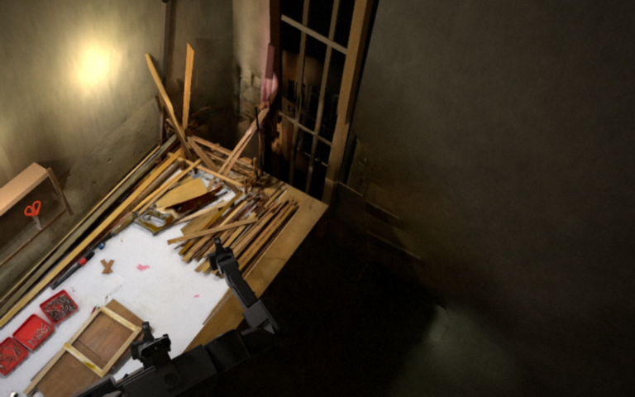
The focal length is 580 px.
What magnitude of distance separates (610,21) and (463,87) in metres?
0.611

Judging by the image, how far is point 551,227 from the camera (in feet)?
8.172

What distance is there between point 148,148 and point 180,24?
62.2cm

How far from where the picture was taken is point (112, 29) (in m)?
2.189

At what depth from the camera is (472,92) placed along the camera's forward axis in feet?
7.571

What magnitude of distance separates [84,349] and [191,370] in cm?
73.2

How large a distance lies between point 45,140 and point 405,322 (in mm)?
2171

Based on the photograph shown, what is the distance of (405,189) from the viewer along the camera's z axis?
2928 mm

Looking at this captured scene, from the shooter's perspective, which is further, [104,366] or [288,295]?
[288,295]

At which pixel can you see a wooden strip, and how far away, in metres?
(120,221), 2.661 metres

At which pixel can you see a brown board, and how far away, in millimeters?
(109,337), 2323 millimeters

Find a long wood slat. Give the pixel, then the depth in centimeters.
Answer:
(21, 303), 236.2 centimeters

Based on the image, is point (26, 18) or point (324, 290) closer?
point (26, 18)

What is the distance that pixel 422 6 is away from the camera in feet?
7.229

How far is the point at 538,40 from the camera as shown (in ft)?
6.573

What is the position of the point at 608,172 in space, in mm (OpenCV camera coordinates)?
(1085, -97, 2157)

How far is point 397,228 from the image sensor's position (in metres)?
3.173

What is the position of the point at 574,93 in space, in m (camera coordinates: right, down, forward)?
(0.906, -0.369, 2.047)

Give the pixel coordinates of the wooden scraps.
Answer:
[247,169]

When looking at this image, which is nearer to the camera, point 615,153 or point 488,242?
point 615,153

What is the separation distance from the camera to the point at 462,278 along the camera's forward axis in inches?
121.75
